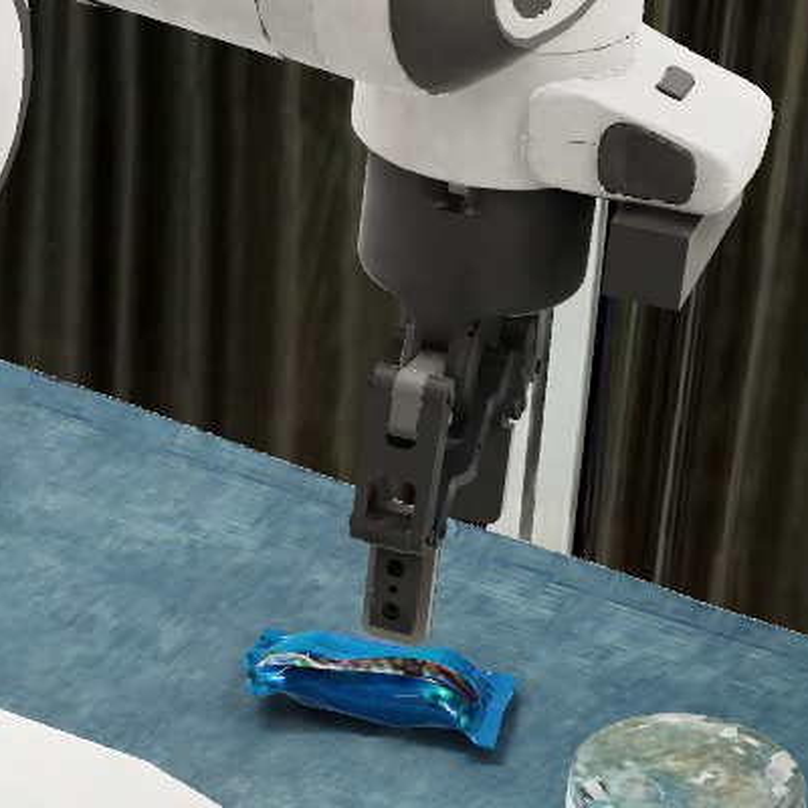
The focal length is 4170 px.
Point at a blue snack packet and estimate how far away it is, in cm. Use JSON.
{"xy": [394, 679], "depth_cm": 182.6}
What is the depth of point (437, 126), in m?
1.29
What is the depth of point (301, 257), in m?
2.14
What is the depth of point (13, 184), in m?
2.19
